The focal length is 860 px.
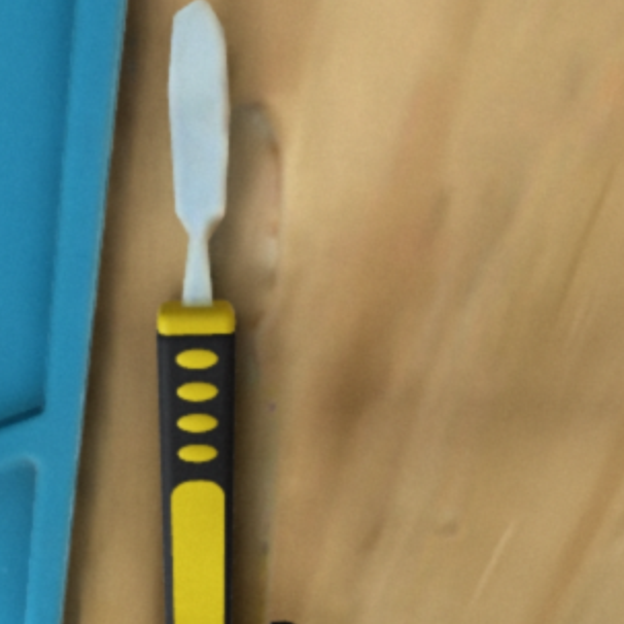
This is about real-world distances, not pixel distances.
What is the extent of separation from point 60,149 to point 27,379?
3.2 cm

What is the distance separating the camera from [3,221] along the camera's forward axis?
4.31 inches

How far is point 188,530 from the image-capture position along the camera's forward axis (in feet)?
0.405

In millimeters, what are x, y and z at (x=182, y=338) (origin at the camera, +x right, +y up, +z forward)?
(-17, -4, 114)

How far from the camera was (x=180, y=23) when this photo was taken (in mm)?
104

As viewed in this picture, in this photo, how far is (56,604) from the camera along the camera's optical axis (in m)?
0.127

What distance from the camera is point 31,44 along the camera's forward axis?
0.104m

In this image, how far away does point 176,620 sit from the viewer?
0.129 metres

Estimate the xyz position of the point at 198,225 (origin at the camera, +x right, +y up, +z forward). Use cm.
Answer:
(-1.5, 1.1, 11.2)

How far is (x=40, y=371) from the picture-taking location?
11.7cm

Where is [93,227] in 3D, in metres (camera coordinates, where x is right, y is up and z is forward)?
(-0.028, 0.011, 0.109)

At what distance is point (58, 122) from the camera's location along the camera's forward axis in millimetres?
107

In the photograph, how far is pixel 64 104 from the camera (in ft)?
0.349
